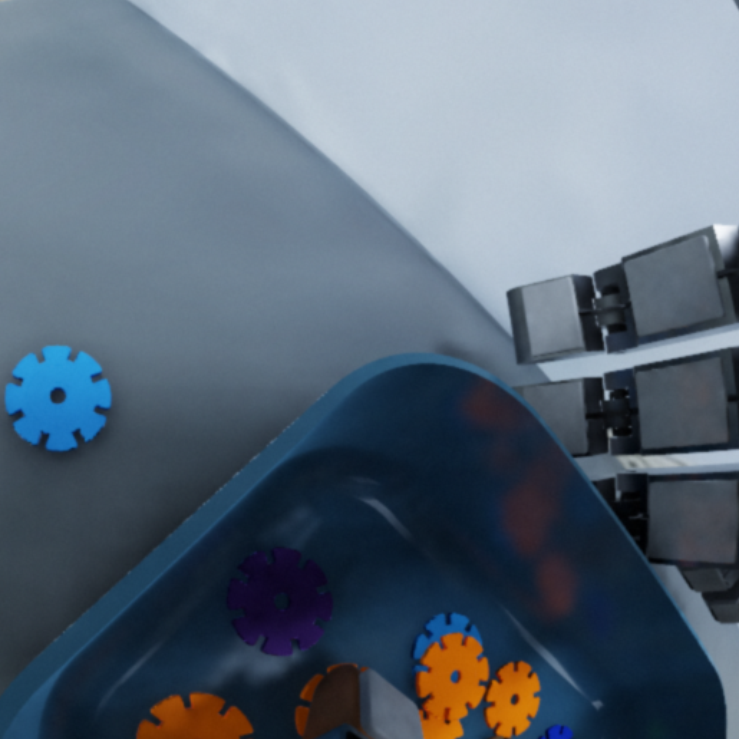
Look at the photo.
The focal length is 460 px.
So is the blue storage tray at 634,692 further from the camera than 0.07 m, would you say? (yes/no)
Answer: yes
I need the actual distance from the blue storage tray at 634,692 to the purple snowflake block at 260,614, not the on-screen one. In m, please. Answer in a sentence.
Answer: It's about 0.177 m.
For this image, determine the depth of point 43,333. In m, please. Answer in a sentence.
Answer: It's about 0.114 m away.
